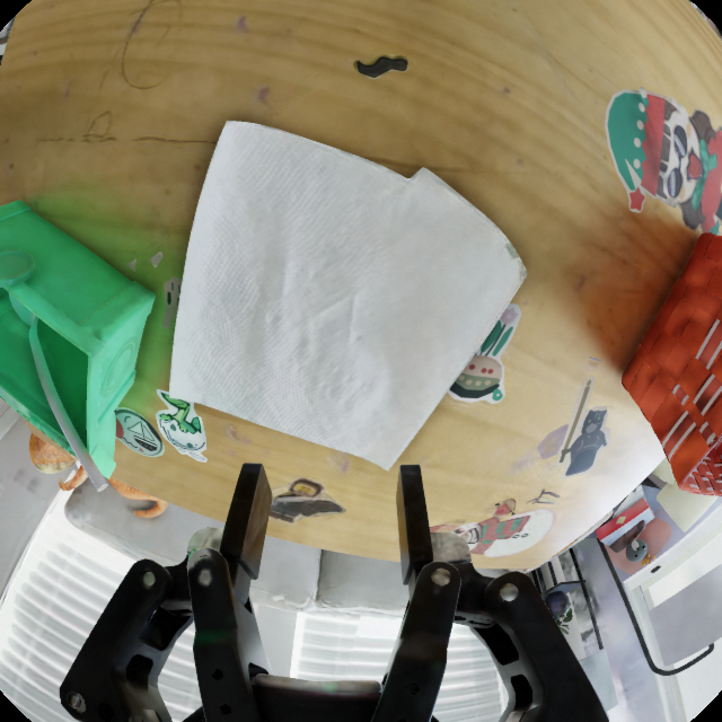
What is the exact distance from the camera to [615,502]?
0.253m

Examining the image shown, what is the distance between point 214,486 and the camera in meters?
0.235

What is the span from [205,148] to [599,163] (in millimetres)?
177

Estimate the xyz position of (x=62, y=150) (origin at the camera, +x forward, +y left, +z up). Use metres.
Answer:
(0.103, 0.159, 0.112)

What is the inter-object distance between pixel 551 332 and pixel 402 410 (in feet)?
0.298

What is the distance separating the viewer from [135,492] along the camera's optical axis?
0.725 meters

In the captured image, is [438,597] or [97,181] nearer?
[438,597]

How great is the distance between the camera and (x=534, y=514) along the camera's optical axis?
25.2cm

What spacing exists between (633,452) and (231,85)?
0.361 metres

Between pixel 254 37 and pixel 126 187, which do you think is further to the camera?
pixel 126 187

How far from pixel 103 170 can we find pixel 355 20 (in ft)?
0.445

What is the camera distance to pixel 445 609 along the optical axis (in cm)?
6.5

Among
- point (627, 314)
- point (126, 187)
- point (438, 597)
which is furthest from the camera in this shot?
point (627, 314)

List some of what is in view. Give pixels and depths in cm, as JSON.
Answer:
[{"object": "white kitchen paper", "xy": [287, 244], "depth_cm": 13.5}]

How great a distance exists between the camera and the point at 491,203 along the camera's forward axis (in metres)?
0.126

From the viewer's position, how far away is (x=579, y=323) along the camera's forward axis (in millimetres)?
154

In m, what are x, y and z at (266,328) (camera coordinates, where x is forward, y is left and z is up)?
(0.158, 0.045, 0.015)

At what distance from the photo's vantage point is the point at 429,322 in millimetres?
151
